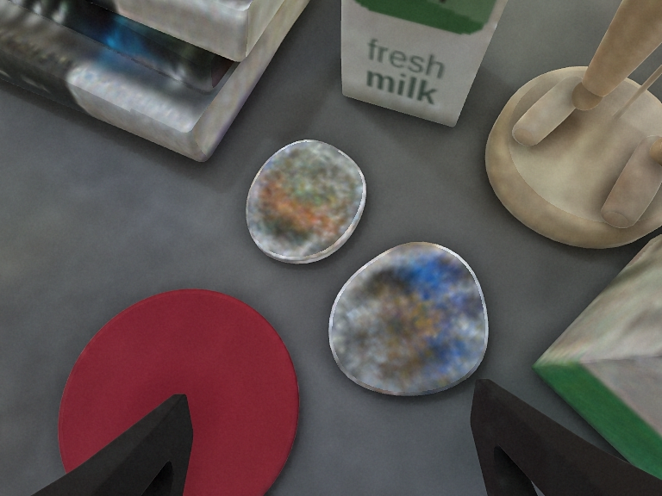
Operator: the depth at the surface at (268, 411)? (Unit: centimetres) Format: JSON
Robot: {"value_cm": 16.1}
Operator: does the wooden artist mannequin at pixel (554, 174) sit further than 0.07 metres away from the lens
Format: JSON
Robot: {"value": true}
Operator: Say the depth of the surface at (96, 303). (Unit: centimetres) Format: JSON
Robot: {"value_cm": 18.0}
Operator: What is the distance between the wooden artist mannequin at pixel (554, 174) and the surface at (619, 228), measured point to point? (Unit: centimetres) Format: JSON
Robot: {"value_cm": 3.0}
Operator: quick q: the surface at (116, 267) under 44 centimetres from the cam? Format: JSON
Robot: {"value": true}
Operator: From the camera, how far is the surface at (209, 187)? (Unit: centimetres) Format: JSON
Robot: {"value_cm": 19.4}
